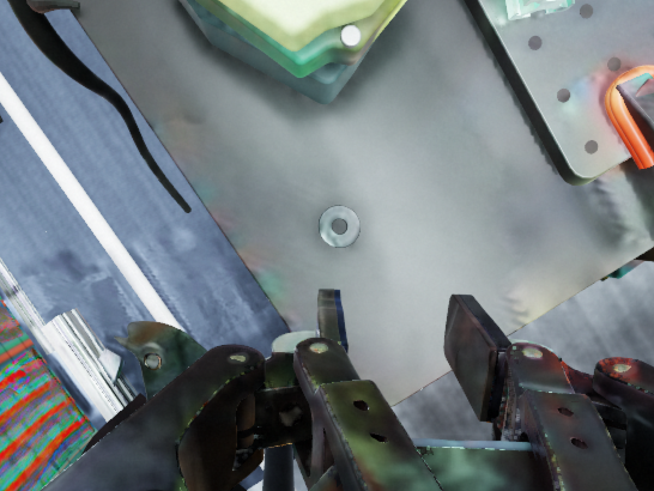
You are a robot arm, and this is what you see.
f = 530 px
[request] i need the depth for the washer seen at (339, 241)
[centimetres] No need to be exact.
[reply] About 24 centimetres.
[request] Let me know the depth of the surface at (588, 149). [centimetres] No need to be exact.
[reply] About 23 centimetres.
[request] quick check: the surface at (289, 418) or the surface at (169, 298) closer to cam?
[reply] The surface at (289, 418).
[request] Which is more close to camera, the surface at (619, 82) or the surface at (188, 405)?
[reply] The surface at (188, 405).
